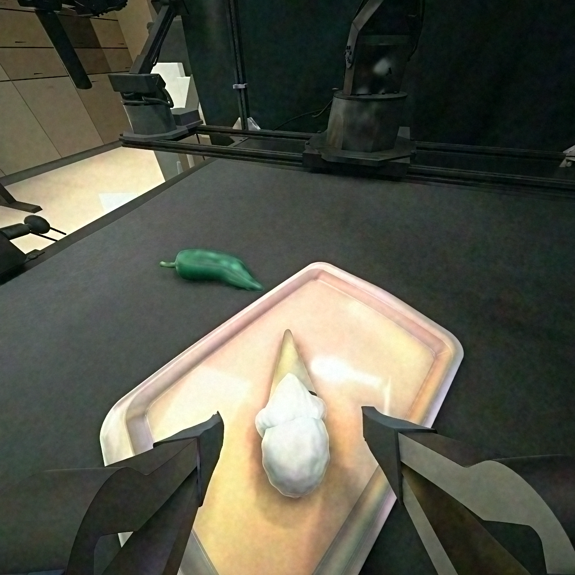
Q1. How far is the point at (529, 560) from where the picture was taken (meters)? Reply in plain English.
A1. The depth is 0.105 m.

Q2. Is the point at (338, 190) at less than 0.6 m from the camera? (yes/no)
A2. yes

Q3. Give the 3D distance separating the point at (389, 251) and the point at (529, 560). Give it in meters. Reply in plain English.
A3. Approximately 0.236 m.

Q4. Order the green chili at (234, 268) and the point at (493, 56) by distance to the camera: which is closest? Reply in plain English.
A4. I'd say the green chili at (234, 268).

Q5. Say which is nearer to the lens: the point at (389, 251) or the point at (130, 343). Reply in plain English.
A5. The point at (130, 343), it seems.

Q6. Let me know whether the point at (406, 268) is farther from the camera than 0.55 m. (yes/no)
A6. no

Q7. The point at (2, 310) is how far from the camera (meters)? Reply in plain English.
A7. I'd say 0.212 m.

